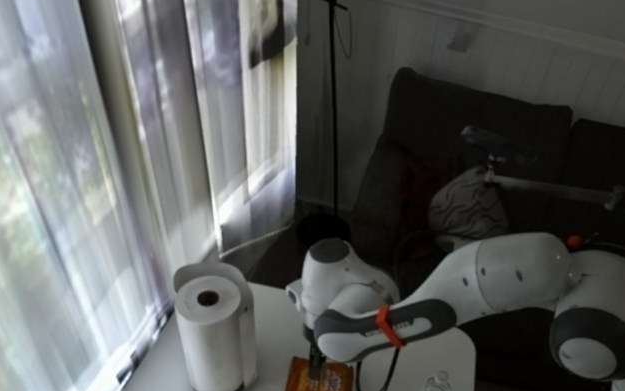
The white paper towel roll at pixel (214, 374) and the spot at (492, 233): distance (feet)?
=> 4.5 ft
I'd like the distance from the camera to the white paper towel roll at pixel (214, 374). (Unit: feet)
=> 3.7 ft
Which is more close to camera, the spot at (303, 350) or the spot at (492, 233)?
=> the spot at (303, 350)
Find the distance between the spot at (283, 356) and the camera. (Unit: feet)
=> 4.2 ft
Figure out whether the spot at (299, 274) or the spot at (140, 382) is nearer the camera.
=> the spot at (140, 382)
